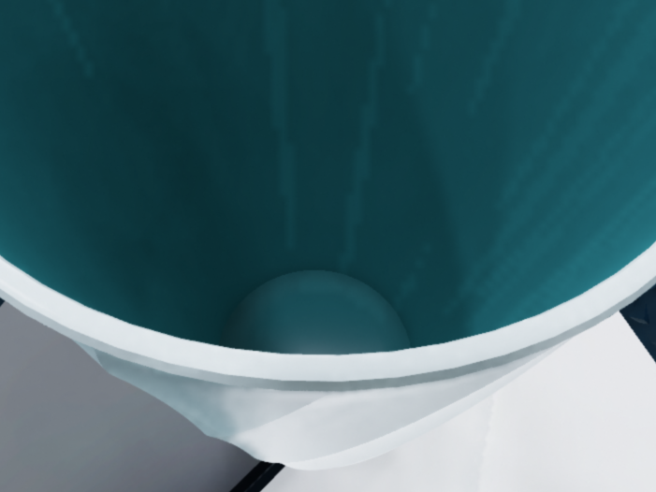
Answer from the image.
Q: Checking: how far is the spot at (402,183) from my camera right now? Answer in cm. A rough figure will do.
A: About 14 cm.
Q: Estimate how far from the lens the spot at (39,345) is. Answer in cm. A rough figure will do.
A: 21 cm, roughly.
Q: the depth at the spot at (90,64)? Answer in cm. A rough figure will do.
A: About 9 cm from the camera.
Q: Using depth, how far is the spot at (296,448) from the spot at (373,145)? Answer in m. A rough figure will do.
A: That's roughly 0.08 m.
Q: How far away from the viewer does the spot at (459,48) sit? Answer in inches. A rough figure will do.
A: Somewhere near 4 in.
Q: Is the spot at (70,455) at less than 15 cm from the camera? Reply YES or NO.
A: NO.
